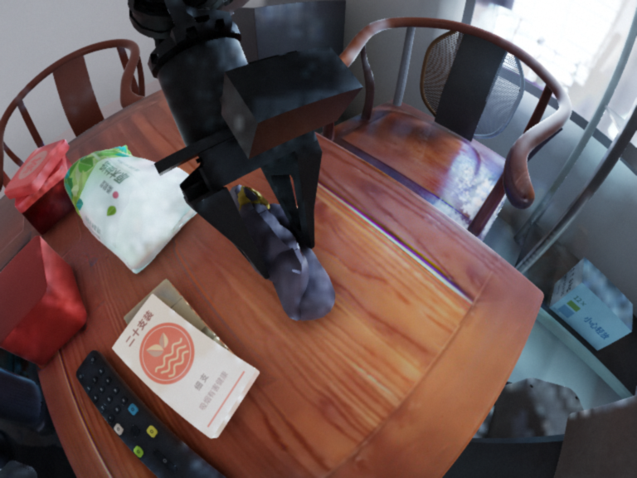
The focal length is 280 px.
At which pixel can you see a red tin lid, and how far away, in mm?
(36, 172), 213 mm

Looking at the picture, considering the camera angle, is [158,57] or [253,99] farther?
[158,57]

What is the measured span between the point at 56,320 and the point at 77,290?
54 millimetres

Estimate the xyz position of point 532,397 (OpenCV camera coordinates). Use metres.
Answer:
(0.476, 0.350, 0.414)

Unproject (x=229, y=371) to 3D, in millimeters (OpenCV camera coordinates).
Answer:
(-55, 82, 153)

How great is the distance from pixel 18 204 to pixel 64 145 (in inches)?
4.04

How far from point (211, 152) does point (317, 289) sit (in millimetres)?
111

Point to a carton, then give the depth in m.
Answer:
(593, 290), 0.602 m

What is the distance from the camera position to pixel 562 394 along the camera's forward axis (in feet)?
1.359

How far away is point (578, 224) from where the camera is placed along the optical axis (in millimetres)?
882

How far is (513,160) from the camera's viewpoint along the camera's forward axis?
40.7cm

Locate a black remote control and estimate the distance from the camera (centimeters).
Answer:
(130,409), 14.5 centimeters

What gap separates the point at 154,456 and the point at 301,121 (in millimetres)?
224

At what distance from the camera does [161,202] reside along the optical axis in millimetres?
228

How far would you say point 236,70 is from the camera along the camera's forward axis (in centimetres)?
7.2

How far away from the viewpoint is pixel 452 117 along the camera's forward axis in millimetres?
836

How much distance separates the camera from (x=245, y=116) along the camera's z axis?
0.076 meters

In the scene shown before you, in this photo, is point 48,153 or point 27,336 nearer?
point 27,336

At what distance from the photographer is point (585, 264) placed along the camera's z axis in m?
0.667

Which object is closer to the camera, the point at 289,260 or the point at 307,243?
the point at 289,260
